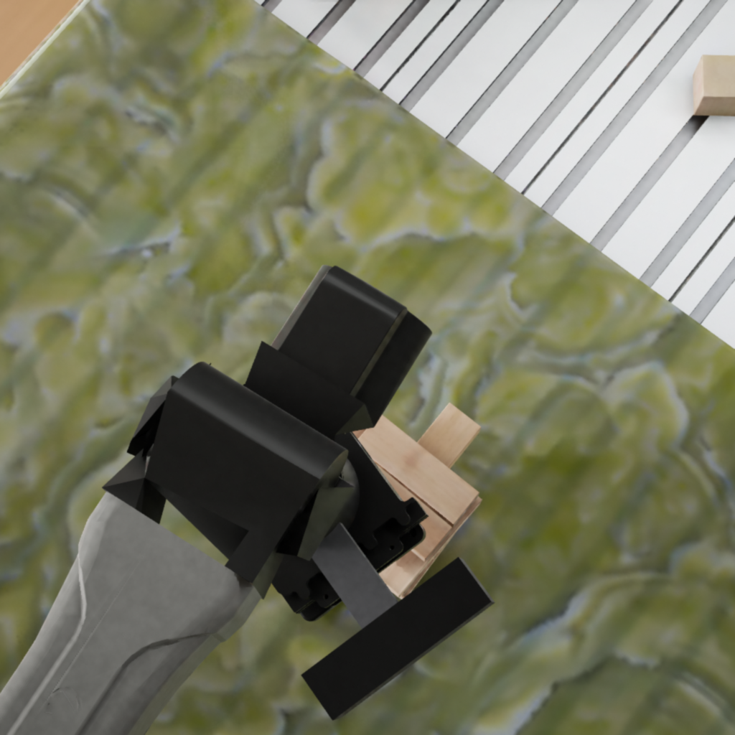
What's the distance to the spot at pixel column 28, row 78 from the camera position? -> It's 100 cm away.
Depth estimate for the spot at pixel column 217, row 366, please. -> Looks like 95 cm.
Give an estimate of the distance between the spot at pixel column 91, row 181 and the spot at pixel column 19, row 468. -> Approximately 20 cm.
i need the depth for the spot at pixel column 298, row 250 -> Its depth is about 97 cm.
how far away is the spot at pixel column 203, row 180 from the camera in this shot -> It's 99 cm away.
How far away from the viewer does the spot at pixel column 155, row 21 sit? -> 101 cm, roughly.
